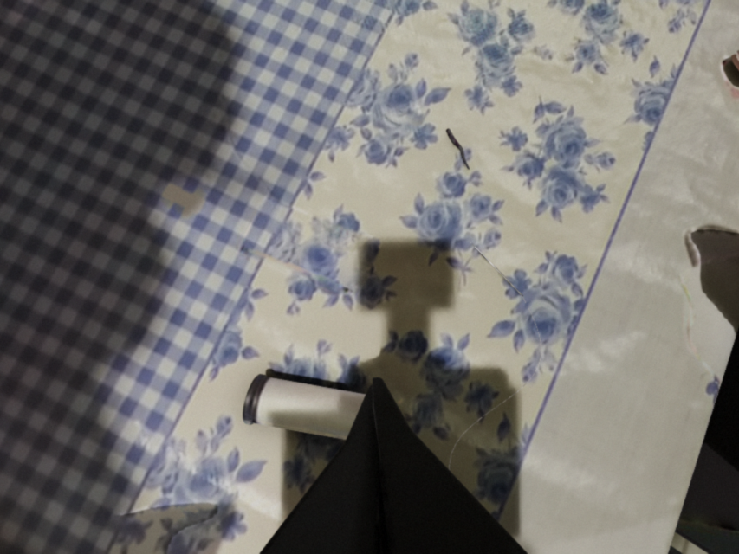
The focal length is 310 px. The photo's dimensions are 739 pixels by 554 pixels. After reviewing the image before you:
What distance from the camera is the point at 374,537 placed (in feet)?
0.150

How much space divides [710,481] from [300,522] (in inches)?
10.60

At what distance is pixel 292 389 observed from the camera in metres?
0.133

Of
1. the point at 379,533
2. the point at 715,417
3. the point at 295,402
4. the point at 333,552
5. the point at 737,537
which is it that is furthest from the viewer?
the point at 715,417

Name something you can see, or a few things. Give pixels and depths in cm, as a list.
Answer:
- white cylinder (317, 415): 12.8 cm

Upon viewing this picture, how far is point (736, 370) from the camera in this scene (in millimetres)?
198

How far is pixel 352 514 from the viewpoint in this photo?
0.050 m

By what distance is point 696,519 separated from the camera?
186 millimetres

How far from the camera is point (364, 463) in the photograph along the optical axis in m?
0.063

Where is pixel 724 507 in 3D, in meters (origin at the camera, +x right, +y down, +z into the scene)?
(0.203, 0.132, 0.179)

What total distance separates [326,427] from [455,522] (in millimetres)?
92

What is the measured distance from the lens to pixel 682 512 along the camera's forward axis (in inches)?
7.55

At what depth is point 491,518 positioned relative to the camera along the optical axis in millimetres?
45

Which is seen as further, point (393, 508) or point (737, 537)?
point (737, 537)

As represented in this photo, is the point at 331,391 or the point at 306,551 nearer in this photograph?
the point at 306,551

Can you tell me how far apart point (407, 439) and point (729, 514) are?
9.66 inches

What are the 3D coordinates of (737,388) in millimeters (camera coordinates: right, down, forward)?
(228, 69, 194)

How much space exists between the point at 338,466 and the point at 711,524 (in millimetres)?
258
